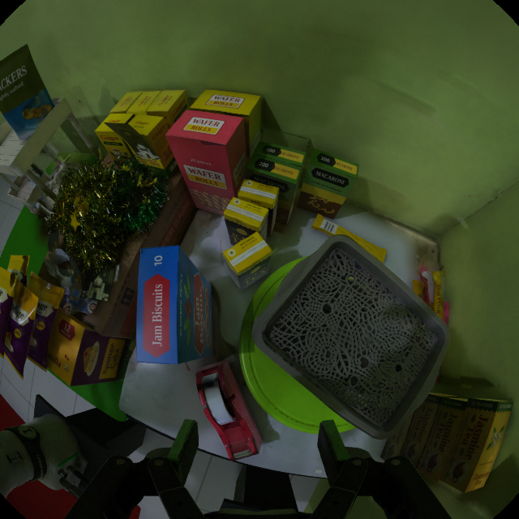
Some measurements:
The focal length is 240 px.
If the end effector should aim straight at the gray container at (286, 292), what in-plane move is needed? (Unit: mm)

33 right, 75 up

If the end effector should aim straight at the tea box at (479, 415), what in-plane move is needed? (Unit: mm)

308 right, 107 down

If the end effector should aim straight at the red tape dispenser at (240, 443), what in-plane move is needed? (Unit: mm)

31 left, 189 down

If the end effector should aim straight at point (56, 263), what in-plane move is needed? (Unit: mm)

358 left, 108 up

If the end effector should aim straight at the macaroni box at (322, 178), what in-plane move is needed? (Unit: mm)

113 right, 262 up

